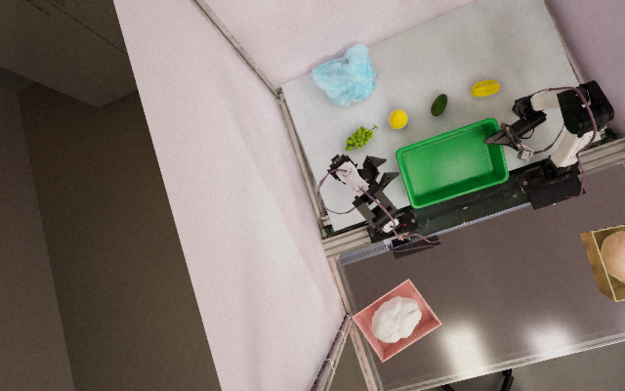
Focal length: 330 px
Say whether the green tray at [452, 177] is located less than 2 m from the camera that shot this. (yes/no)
yes
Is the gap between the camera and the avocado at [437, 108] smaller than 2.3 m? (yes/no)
yes
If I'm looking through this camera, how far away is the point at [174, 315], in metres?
Close to 2.42 m.
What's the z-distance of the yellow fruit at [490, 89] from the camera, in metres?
The depth is 1.33 m.
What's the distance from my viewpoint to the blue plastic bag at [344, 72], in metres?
The camera is 1.41 m from the blue plastic bag at [344, 72].
